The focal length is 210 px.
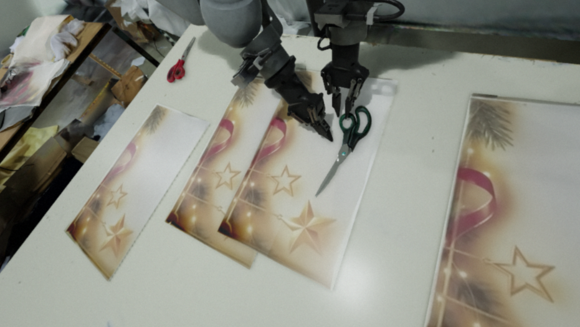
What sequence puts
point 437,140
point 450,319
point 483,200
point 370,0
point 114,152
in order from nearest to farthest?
point 370,0 < point 450,319 < point 483,200 < point 437,140 < point 114,152

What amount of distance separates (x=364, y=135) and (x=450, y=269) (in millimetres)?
289

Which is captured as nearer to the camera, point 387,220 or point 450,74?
point 387,220

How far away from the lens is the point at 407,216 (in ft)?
1.306

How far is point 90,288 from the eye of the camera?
22.50 inches

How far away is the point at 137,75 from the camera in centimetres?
168.3

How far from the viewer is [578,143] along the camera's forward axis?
0.351m

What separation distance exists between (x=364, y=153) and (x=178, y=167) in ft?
1.687

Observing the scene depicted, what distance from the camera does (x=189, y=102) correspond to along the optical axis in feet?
2.389

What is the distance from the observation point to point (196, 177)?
59.4 centimetres

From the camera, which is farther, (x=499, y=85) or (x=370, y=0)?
(x=499, y=85)

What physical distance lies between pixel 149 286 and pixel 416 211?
0.618 metres

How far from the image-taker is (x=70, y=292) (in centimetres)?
58.6

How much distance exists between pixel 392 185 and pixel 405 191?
0.027m

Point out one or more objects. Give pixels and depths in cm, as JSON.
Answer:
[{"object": "red handled scissors", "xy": [175, 74], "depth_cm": 79.3}]

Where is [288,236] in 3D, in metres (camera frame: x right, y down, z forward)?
(-0.002, 0.156, 0.454)

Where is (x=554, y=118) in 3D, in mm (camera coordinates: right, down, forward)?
(488, -82, 375)

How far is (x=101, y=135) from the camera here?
1598 millimetres
